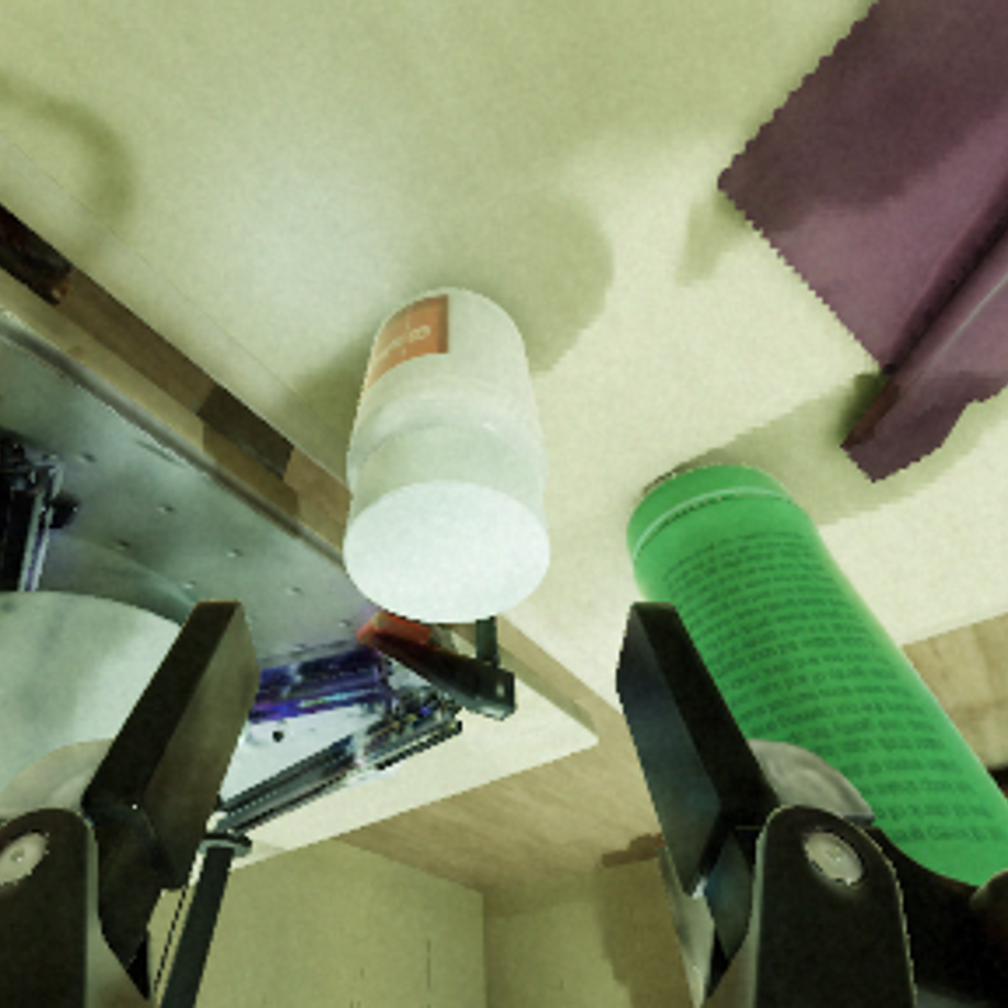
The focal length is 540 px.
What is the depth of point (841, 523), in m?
0.233
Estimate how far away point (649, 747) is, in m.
0.085
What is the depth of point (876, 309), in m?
0.169
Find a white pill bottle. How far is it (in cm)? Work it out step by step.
Position in the image: (463, 376)
Endpoints: (364, 388), (531, 388)
Size in the image = 531 − 364 = 167 px
True size ≈ 4.2 cm
Depth = focal length × true size / size in the image = 540 × 4.2 / 167 = 13.6 cm
